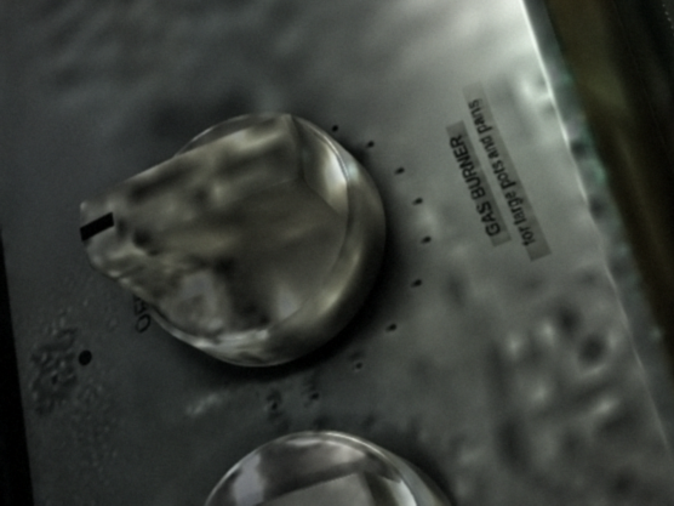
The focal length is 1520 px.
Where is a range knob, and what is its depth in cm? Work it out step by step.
Position in the image: (235, 236)
Edge pixels: (145, 306), (370, 176)
Size in the image = √((370 − 145)² + (306 − 176)²) = 260 px
Real size ≈ 5.1 cm
Distance from the camera = focal length × real size ÷ size in the image = 1520 × 5.1 ÷ 260 = 29.8 cm
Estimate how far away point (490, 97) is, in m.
0.31
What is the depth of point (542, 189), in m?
0.30
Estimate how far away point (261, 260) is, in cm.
29.2
